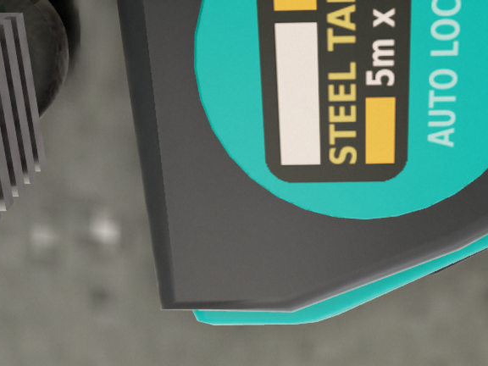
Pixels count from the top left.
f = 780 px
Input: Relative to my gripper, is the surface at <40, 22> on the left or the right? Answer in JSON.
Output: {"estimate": "left"}
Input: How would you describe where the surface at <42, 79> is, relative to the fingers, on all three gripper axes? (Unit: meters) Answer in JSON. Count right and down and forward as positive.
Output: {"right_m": -0.054, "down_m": 0.008, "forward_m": 0.017}
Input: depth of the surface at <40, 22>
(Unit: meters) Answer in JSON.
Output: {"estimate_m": 0.136}
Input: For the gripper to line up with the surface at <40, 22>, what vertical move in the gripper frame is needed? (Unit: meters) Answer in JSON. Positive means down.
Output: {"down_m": -0.002}
